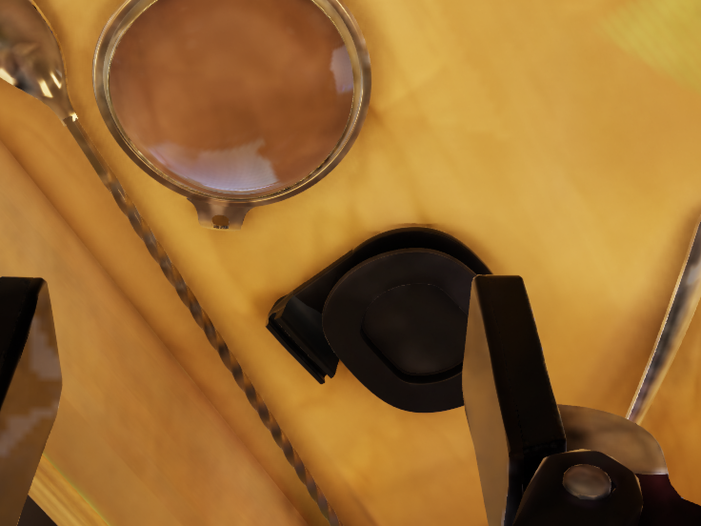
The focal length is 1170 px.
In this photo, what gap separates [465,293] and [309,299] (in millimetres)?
49

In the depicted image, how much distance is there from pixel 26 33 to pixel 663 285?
8.08 inches

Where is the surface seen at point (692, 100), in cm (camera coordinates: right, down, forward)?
(9.6, -4.6, 33.2)

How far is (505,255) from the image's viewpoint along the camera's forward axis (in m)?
0.361

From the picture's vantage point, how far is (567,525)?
0.405 feet

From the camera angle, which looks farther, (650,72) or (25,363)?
(650,72)

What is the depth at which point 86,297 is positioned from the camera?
34.6 cm

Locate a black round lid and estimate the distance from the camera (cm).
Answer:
(410, 326), 36.2 cm

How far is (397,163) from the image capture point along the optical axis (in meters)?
0.343

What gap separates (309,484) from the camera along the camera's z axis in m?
0.410

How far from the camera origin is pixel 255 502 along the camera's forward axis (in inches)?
15.57

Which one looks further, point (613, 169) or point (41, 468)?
point (613, 169)

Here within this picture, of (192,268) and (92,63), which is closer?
(92,63)

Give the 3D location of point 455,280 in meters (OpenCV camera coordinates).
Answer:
(0.031, 0.005, 0.348)

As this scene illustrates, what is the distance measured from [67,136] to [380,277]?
101 millimetres

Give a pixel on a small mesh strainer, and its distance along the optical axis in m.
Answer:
(299, 78), 0.307 m

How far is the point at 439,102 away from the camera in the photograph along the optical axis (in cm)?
33.2

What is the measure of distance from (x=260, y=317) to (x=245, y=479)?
0.060 m

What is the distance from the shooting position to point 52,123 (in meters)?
0.335
